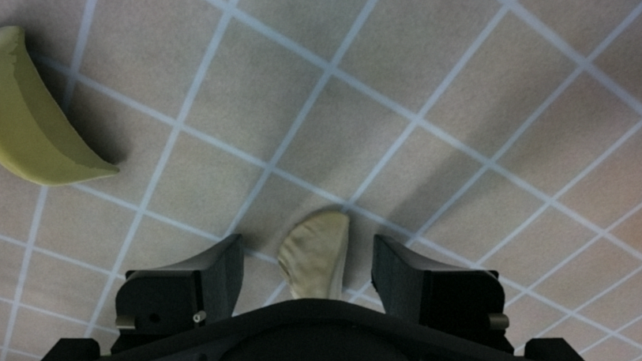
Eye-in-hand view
Roughly how far is the surface at (513, 204) from the surface at (144, 29) in the actual scene? -> 6.5 inches
Report the depth value at the light green dumpling seen at (37, 134). -> 4.9 inches
Is the beige dumpling seen at (311, 268) nearer the camera than the surface at (60, 298), or is it the reverse? -> the beige dumpling seen at (311, 268)
Looking at this photo, what's the depth of the surface at (513, 204)? -> 6.9 inches
Report the depth value at the surface at (144, 29). -> 5.0 inches
By what amount is the surface at (32, 310) deeper than the surface at (216, 48)? -> 2.7 inches
Quick one: depth of the surface at (5, 198)? -> 6.3 inches
